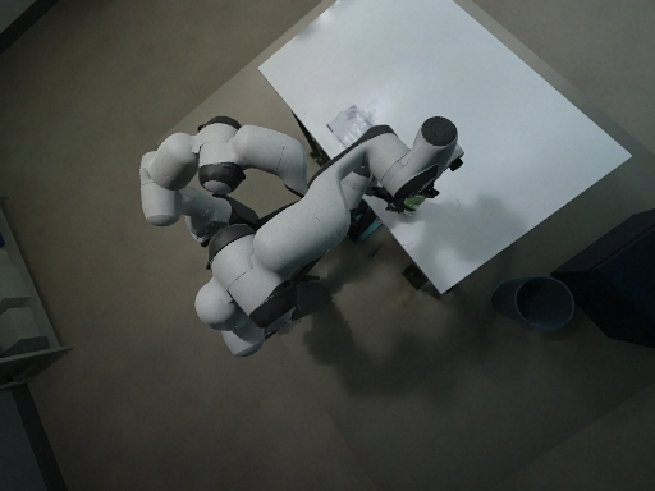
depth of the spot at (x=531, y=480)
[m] 1.54 meters
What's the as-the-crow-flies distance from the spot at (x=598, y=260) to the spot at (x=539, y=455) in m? 1.12 meters
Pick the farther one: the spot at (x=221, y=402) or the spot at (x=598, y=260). the spot at (x=221, y=402)
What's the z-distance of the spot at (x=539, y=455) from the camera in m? 1.55 meters
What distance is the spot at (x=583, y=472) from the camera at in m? 1.50 meters
